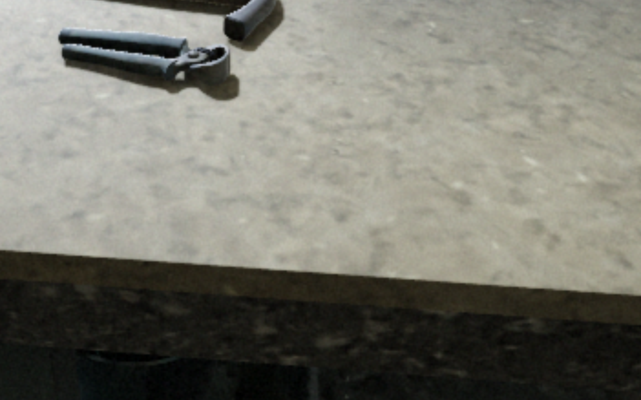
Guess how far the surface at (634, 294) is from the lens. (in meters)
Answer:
0.483 m
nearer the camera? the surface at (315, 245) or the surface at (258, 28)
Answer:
The surface at (315, 245)
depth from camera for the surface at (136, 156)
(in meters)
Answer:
0.527 m
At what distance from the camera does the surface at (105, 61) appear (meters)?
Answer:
0.602 m
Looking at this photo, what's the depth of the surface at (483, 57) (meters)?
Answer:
0.683 m
